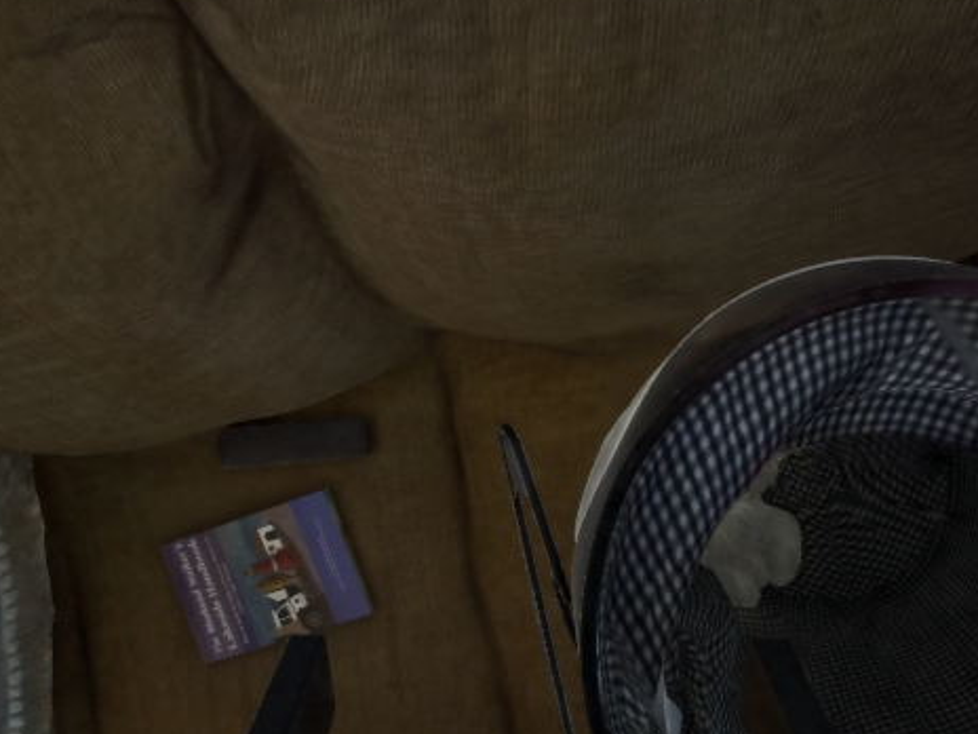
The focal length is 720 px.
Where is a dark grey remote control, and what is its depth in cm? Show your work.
Position in the image: (268, 439)
Edges: (217, 449), (368, 435)
Apparent span = sqrt((368 - 217)**2 + (449 - 435)**2) = 152 px
Physical span ~ 18.0 cm
Depth = focal length * physical span / apparent span = 720 * 18.0 / 152 = 85.3 cm
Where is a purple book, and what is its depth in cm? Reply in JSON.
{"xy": [270, 549], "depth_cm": 83.6}
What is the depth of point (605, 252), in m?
0.47
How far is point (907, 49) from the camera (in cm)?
35.1
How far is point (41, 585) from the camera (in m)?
0.86
